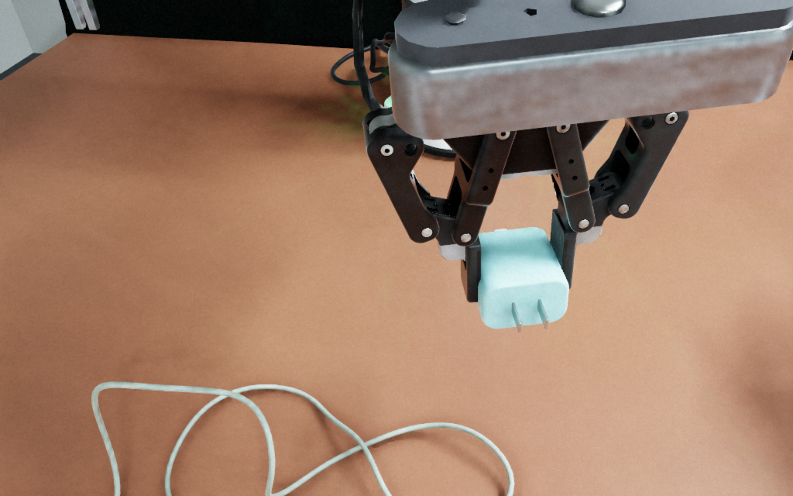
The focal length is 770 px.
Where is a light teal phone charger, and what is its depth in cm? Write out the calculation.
Pixel: (510, 269)
Endpoints: (523, 227), (523, 325)
Span in pixels = 325 − 227 = 98 px
Actual span ≈ 5.1 cm
Distance from the camera = focal length × actual span / span in pixels = 770 × 5.1 / 98 = 40.1 cm
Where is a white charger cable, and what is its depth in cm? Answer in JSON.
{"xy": [117, 480], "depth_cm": 46.9}
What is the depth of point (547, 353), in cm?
56.0
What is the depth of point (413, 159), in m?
0.322
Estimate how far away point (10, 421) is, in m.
0.562
